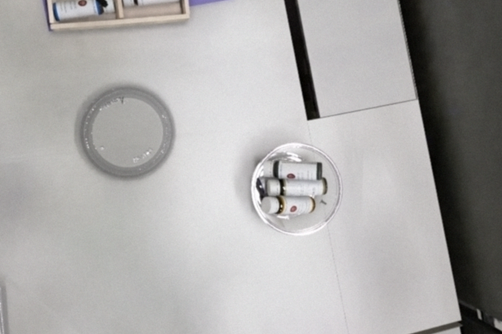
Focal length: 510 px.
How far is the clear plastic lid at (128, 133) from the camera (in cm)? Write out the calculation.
Physical size ≈ 13.5 cm
Edges: (90, 96), (163, 168)
Size in pixels = √((163 − 90)² + (168 − 96)²) = 103 px
Distance from the camera = focal length × physical size ÷ size in pixels = 510 × 13.5 ÷ 103 = 66.8 cm
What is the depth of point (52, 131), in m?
0.675
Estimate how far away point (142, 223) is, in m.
0.688
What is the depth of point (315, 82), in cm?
73.2
